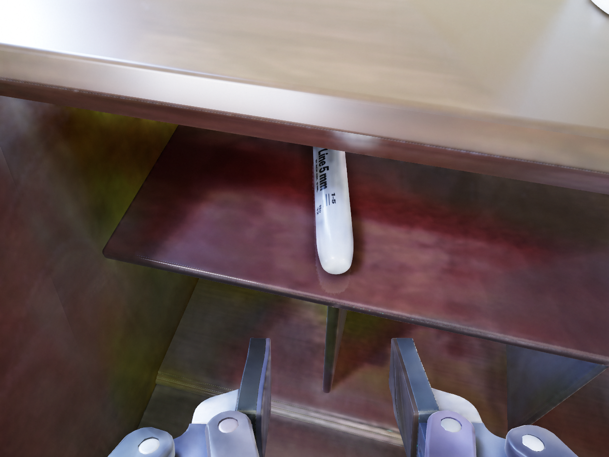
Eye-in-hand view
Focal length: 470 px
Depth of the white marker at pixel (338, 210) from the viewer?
around 9.0 inches

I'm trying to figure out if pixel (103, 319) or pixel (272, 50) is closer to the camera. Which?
pixel (272, 50)

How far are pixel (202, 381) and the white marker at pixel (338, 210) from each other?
around 6.9 inches

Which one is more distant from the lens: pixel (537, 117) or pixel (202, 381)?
pixel (202, 381)

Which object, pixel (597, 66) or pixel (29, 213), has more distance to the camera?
pixel (29, 213)

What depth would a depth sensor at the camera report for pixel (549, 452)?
around 4.4 inches

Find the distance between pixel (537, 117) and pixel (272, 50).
around 2.9 inches

